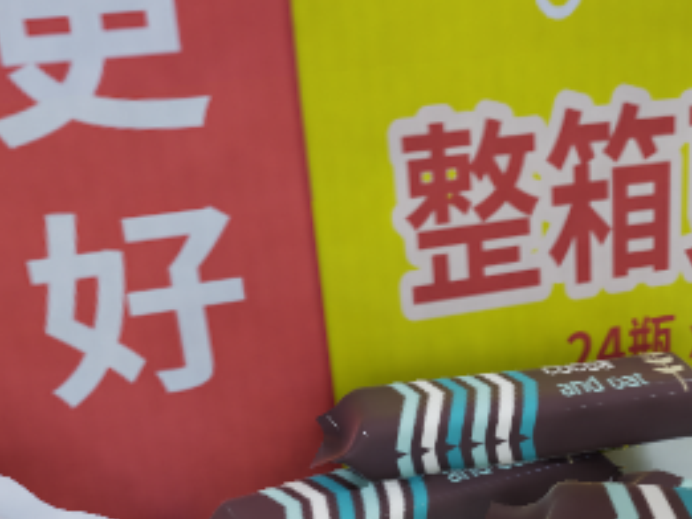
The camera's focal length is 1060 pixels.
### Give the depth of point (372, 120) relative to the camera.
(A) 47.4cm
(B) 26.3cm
(B) 26.3cm

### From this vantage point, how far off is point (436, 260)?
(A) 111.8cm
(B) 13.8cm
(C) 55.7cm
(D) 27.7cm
(D) 27.7cm

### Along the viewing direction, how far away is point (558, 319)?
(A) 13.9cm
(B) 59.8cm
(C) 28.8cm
(C) 28.8cm

